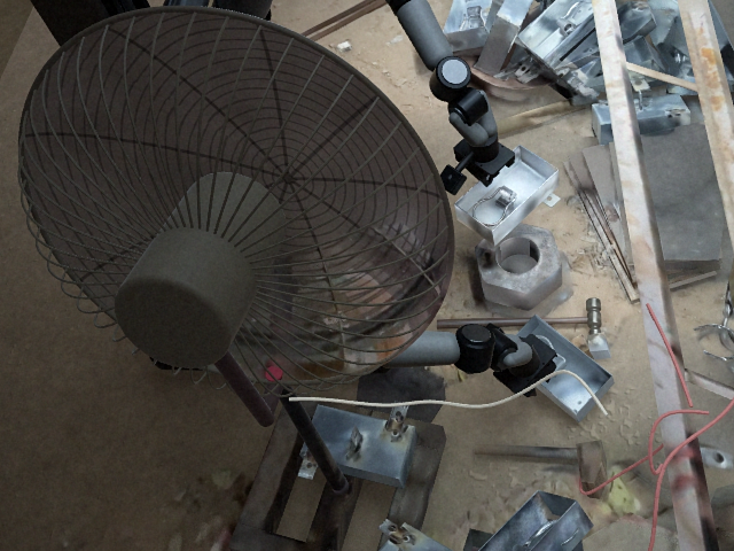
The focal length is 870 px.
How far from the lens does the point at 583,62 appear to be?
1.871 m

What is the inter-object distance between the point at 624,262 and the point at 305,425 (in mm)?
779

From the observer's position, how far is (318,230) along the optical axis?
40.07 inches

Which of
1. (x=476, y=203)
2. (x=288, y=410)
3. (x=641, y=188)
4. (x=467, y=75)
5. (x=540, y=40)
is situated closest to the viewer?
(x=288, y=410)

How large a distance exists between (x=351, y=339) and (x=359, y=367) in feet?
0.121

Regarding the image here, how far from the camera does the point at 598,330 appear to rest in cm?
163.7

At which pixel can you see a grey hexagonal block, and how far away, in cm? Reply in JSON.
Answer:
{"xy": [535, 265], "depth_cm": 175.8}

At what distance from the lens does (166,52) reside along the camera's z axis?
89.0 centimetres

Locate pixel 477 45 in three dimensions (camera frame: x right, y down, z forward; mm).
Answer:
(252, -524, 1973)

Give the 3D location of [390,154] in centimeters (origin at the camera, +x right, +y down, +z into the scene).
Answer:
(2.5, -12.6, 90.2)

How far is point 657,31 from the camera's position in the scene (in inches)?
75.89

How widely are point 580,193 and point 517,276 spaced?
0.914 ft

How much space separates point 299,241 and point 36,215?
0.310 metres

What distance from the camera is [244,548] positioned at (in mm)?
1507

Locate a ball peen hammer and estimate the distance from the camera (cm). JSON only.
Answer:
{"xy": [593, 315], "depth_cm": 165.2}

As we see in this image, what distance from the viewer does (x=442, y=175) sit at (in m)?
1.582

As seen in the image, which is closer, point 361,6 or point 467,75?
point 467,75

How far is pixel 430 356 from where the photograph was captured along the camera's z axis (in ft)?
4.458

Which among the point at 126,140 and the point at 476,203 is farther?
the point at 476,203

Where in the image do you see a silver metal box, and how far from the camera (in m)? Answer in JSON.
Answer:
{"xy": [484, 202], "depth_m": 1.697}
